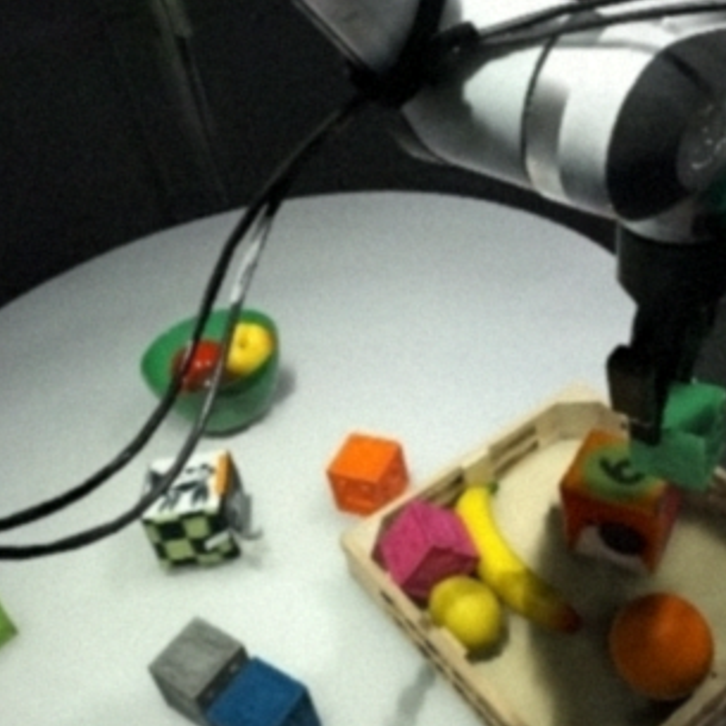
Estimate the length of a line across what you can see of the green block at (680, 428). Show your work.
True size ≈ 7.4 cm
Endpoints: (666, 480), (694, 381)
Size in pixels = √((694 − 666)² + (480 − 381)²) = 103 px
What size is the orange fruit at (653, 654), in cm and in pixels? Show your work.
True size ≈ 6.8 cm
Endpoints: (628, 680), (697, 611)
Size in pixels = √((697 − 628)² + (680 − 611)²) = 98 px
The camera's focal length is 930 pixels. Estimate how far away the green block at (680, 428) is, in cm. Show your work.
Depth = focal length × true size / size in pixels = 930 × 7.4 / 103 = 66.8 cm
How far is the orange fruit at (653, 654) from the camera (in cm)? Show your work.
Depth = focal length × true size / size in pixels = 930 × 6.8 / 98 = 64.5 cm
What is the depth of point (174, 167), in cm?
153.5
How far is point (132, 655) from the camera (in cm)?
79.3
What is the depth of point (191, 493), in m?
0.83
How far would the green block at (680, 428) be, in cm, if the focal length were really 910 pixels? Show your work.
Depth = focal length × true size / size in pixels = 910 × 7.4 / 103 = 65.4 cm
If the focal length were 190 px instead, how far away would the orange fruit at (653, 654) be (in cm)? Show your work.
Depth = focal length × true size / size in pixels = 190 × 6.8 / 98 = 13.2 cm
